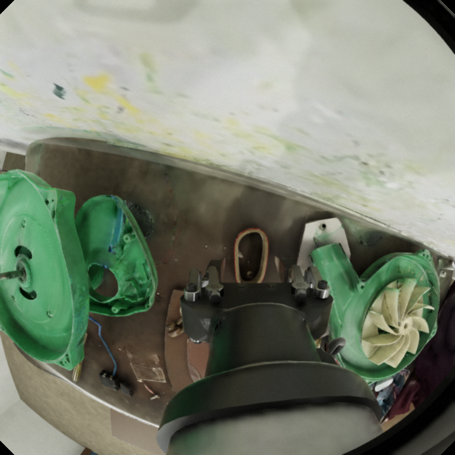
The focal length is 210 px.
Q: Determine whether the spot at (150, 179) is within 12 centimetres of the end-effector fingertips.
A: No.
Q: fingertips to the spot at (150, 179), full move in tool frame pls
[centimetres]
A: The gripper should go 12.9 centimetres to the left, 9.1 centimetres up and 4.0 centimetres forward.
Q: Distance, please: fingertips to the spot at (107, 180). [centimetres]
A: Looks like 22.4 centimetres.
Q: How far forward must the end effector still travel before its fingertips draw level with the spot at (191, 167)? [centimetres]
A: Something like 1.4 centimetres.
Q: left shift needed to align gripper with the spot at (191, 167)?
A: Yes.
